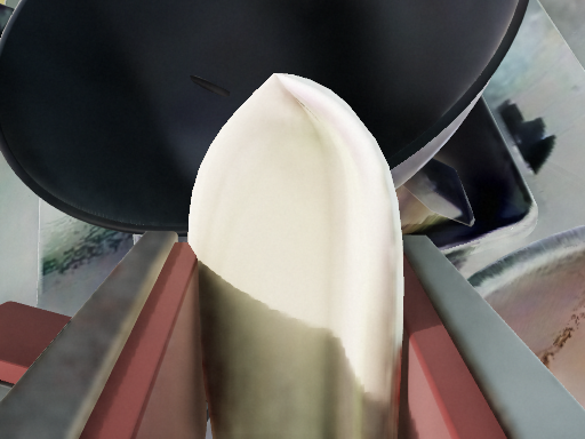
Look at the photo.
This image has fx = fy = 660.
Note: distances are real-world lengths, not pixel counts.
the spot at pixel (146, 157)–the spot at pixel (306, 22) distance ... 162 mm.
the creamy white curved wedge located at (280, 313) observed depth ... 59 mm.
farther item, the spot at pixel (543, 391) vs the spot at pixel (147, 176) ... The spot at pixel (147, 176).
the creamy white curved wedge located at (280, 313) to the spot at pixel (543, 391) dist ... 25 mm.
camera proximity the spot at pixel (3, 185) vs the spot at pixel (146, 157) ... The spot at pixel (146, 157).
